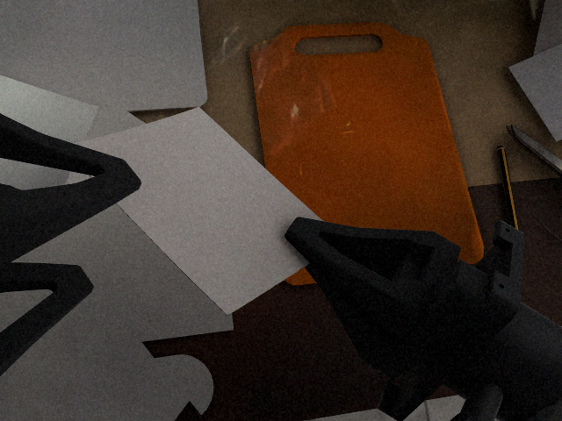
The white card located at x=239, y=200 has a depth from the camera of 29 cm.
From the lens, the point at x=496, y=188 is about 48 cm away.
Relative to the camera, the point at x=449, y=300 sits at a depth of 23 cm.
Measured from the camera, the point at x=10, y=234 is 14 cm away.
